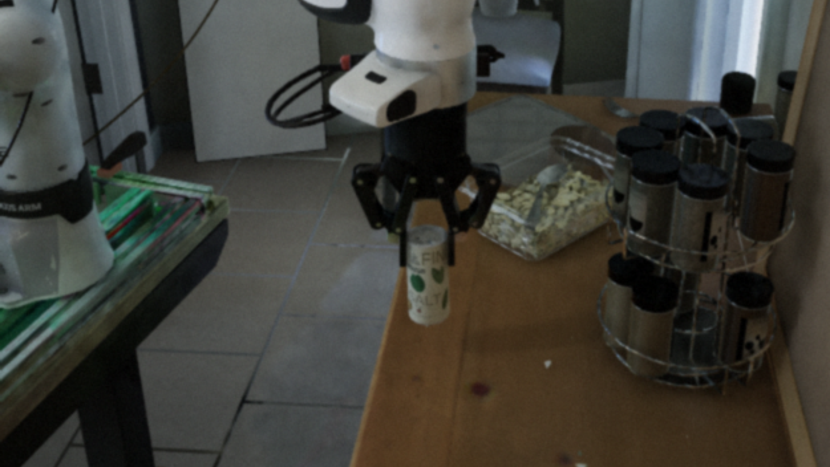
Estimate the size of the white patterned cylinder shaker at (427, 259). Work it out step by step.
Physical size: about 9.8 cm
Edges: (426, 224), (429, 324)
Apparent size = sqrt((429 - 426)^2 + (324 - 224)^2) = 100 px
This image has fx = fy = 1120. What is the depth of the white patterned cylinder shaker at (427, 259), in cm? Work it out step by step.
Distance from the camera = focal length * physical size / apparent size = 1120 * 9.8 / 100 = 109.8 cm
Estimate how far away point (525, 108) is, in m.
1.613
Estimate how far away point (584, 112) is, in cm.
163.3
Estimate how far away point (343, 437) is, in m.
2.268
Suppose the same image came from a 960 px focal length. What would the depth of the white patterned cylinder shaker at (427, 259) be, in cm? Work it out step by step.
Distance from the camera = focal length * physical size / apparent size = 960 * 9.8 / 100 = 94.1 cm
